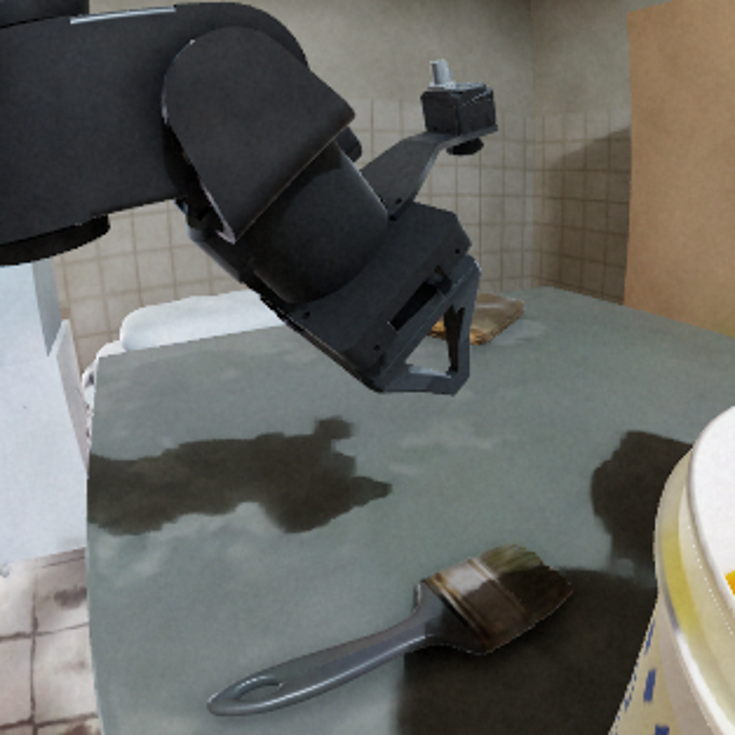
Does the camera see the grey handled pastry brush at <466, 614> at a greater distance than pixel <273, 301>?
yes
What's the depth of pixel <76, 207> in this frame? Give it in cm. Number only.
11.5
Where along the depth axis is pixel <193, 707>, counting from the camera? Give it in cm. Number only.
19.9
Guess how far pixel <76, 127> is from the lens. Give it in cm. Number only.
10.6
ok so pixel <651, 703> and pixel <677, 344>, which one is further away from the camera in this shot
pixel <677, 344>
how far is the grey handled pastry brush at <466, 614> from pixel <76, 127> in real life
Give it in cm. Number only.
27.1
